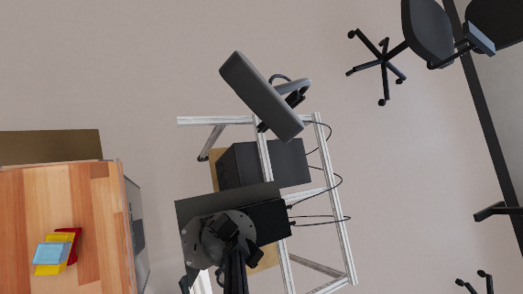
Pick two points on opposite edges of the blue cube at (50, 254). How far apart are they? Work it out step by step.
True size ≈ 3.4 cm
Edges: (50, 240), (51, 264)
Apparent size = √((51 - 50)² + (264 - 240)²) = 24 px
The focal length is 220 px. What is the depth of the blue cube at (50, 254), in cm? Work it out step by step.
Depth = focal length · true size / apparent size = 220 · 3.4 / 24 = 31.2 cm
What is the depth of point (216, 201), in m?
0.50
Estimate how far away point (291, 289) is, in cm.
55.5
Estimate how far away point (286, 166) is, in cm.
70.2
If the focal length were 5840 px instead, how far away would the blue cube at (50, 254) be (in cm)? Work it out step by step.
Depth = focal length · true size / apparent size = 5840 · 3.4 / 24 = 827.3 cm
